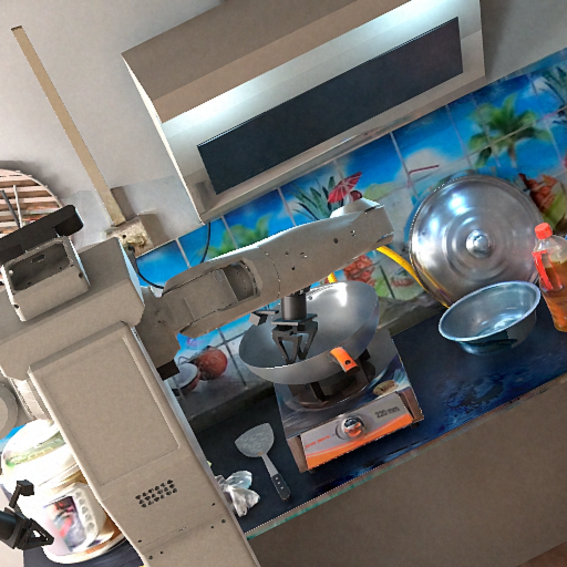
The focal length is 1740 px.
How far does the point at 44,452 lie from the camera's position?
12.550 ft

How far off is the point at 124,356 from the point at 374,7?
1.002 m

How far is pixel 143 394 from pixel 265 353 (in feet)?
3.476

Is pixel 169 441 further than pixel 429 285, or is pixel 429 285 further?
pixel 429 285

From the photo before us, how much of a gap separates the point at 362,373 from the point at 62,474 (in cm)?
69.7

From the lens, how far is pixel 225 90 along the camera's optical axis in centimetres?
348.0

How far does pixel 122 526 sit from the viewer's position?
3087 mm

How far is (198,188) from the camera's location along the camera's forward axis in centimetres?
390.7

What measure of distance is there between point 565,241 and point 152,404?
1296 mm

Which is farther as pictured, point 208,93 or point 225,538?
point 208,93

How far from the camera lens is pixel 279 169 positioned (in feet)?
13.121

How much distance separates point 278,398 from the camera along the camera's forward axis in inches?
156.92

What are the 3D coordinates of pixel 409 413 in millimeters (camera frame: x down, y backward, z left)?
(283, -3776, -273)

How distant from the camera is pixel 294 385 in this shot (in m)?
3.949

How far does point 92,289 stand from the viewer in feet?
9.460

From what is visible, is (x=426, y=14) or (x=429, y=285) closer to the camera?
(x=426, y=14)

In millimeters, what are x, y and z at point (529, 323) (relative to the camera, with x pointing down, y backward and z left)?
(92, -3948, -560)
